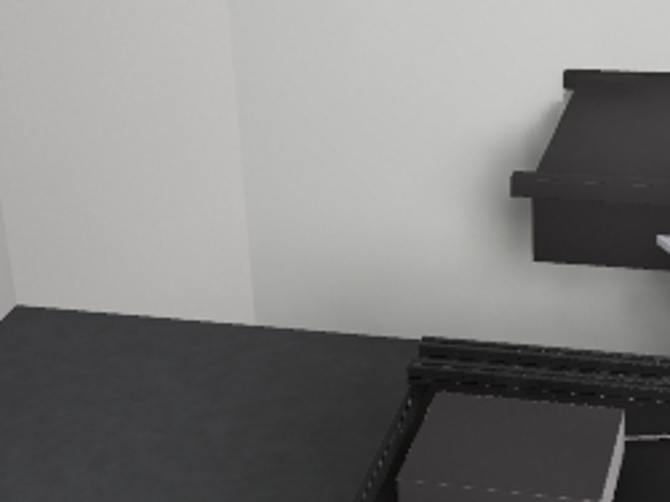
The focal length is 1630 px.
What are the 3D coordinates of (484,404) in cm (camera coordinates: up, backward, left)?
(-21.0, -223.3, -20.5)

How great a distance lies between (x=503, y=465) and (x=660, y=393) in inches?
14.13

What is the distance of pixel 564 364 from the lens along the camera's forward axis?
2.448 metres

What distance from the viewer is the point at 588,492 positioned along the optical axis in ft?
6.635

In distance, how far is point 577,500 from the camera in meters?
2.012

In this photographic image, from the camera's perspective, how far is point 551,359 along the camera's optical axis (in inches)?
96.24

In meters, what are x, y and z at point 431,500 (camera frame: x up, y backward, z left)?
(-0.318, -2.074, -0.122)

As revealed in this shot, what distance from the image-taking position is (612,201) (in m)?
3.123

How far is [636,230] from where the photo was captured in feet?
10.424

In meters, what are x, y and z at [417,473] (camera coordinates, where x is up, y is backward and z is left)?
(-0.285, -2.083, -0.106)

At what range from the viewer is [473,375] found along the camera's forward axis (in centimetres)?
241.0

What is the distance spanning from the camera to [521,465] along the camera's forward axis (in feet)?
6.845

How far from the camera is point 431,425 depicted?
218.9 centimetres
